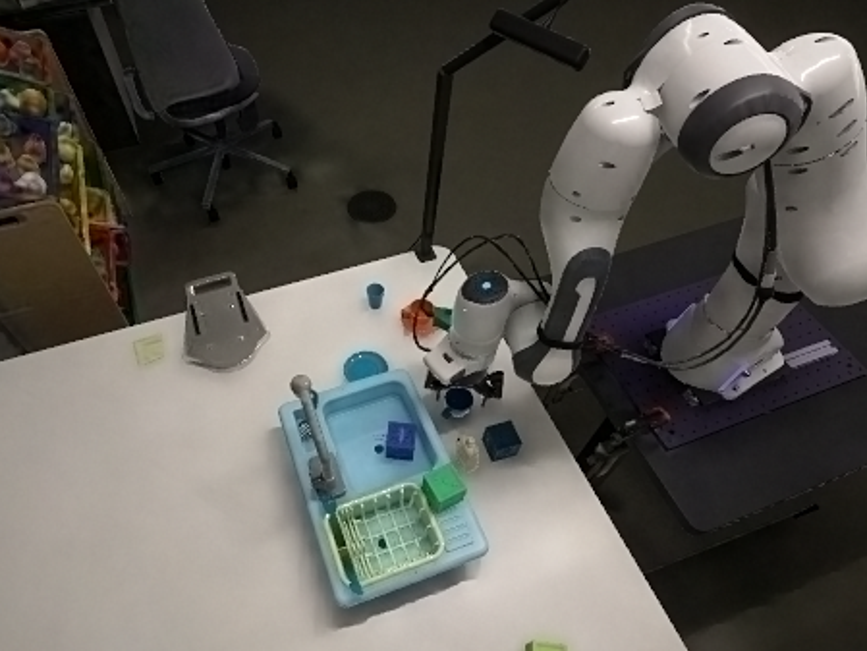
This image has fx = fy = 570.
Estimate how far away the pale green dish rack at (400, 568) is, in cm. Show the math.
Actual size ≈ 18.0 cm
Opposite edges: (332, 553), (433, 515)
Apparent size = √((433 - 332)² + (553 - 515)²) = 108 px
Depth = focal length × actual size / apparent size = 570 × 18.0 / 108 = 95.0 cm
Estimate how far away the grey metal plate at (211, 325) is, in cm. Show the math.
Actual size ≈ 17.8 cm
Opposite edges: (183, 344), (250, 304)
Apparent size = √((250 - 183)² + (344 - 304)²) = 78 px
Depth = focal length × actual size / apparent size = 570 × 17.8 / 78 = 130.1 cm
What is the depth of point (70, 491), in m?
1.107
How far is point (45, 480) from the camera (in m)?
1.121
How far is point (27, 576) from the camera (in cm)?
102.0
